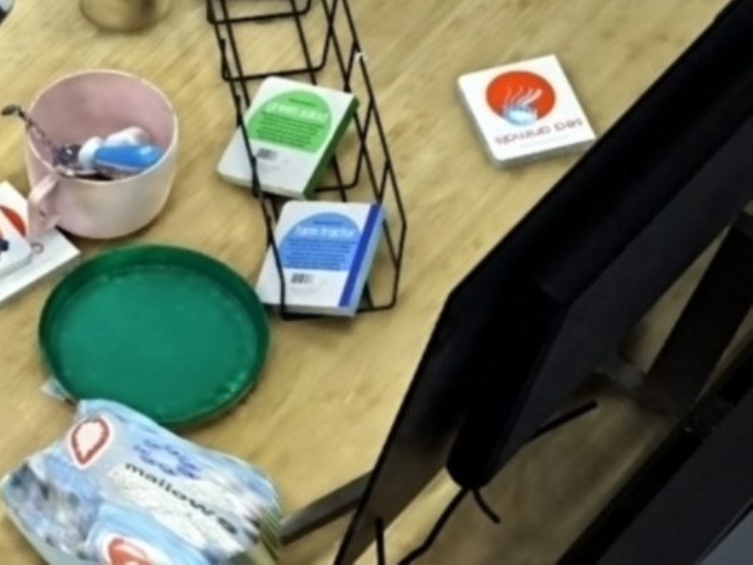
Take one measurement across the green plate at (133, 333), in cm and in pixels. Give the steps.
Real size ~ 18.6 cm
Opposite edges: (44, 303), (263, 362)
Size in pixels = sqrt((263 - 44)**2 + (362 - 303)**2) = 227 px
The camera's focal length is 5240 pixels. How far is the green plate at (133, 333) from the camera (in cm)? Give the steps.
Distance from the camera = focal length * real size / size in pixels = 5240 * 18.6 / 227 = 429.4 cm
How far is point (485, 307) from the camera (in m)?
3.795
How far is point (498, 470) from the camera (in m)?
4.019
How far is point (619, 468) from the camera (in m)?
4.184
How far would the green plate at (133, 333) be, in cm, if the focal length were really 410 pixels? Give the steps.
Distance from the camera = focal length * real size / size in pixels = 410 * 18.6 / 227 = 33.6 cm
